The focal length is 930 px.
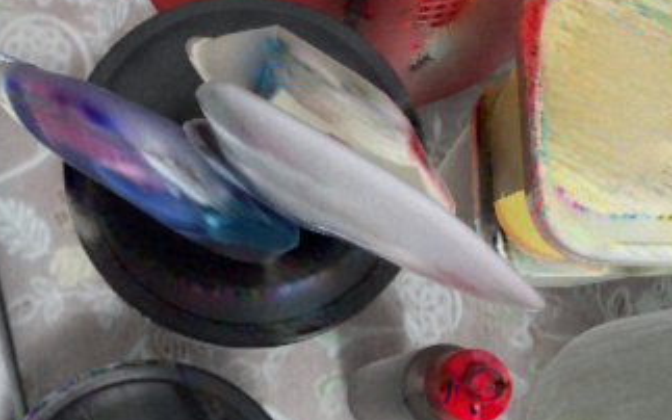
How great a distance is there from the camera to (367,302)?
1.084 feet

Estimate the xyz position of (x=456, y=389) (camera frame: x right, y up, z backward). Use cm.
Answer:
(4.0, -6.2, -32.6)

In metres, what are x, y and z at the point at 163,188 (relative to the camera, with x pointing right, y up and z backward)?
(-0.052, 0.007, -0.278)

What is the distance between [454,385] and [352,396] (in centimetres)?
13.4

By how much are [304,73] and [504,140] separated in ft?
0.42

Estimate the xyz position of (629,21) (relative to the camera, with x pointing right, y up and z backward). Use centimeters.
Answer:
(10.4, 6.7, -35.5)

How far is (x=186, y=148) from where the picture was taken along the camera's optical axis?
273mm

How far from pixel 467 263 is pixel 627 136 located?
0.507 feet

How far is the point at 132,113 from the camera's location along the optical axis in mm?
285

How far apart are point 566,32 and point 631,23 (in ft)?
0.08

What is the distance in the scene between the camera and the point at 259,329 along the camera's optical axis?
0.32m

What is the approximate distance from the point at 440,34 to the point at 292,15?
0.13 metres

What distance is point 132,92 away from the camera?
0.34 m

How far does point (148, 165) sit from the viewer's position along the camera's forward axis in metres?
0.28

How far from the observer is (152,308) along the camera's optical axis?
31.5 cm

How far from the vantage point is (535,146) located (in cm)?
33.4

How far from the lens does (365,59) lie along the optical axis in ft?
1.15
